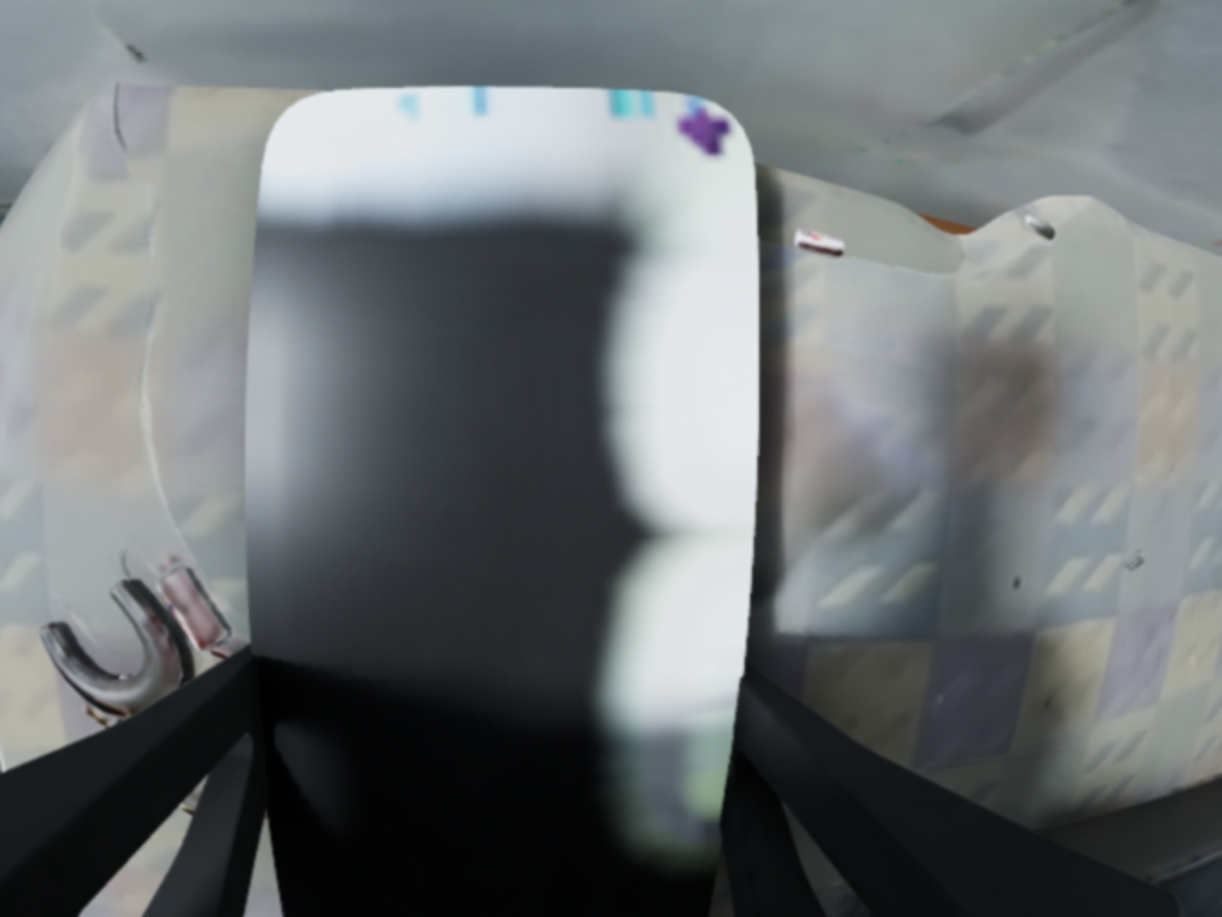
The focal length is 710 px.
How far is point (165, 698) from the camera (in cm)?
7.4
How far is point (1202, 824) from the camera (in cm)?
9.7
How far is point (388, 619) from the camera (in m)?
0.092
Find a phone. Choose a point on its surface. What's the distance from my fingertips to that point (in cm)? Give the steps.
Where the fingertips would meet: pixel (495, 688), depth: about 10.2 cm
Phone: pixel (516, 553), depth: about 9.2 cm
Forward = object depth - fingertip depth = 9.2 - 10.2 = -1.0 cm
Right of the fingertips: about 0.4 cm
Down from the fingertips: about -2.4 cm
Straight-line distance = sqrt(forward^2 + right^2 + down^2) = sqrt((-1.0)^2 + 0.4^2 + (-2.4)^2) = 2.6 cm
